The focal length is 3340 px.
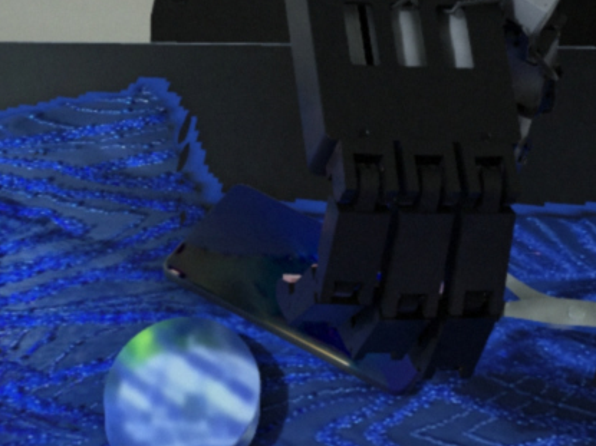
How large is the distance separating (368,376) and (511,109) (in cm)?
24.0

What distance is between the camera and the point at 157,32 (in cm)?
270.1

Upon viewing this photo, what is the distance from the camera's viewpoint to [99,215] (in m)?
2.011

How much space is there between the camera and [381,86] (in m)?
1.736

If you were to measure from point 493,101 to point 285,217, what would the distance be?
0.282 metres

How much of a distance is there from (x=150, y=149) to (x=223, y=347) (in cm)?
17.9

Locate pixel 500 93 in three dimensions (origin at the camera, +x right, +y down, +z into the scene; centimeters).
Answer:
(10.6, -6.8, 175.2)

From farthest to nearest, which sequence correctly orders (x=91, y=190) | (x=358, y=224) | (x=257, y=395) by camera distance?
(x=91, y=190) > (x=257, y=395) > (x=358, y=224)

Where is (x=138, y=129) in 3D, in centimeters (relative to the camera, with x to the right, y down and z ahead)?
(-9.8, -5.7, 205.8)

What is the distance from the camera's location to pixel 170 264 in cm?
197.6

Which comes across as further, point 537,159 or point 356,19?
point 537,159

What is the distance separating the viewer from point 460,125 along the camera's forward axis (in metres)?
1.736

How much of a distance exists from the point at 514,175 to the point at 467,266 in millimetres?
54

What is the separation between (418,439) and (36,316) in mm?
238

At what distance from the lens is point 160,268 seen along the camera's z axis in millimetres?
1984

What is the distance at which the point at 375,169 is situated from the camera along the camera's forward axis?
171.0cm

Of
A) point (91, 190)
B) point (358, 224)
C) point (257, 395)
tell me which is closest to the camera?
point (358, 224)

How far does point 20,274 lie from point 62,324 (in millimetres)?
46

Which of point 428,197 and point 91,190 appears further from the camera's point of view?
point 91,190

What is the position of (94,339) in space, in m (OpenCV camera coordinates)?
(-0.119, 0.068, 1.948)

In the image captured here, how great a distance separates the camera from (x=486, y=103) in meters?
1.747

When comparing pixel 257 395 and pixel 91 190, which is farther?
pixel 91 190

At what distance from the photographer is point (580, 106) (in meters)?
2.081
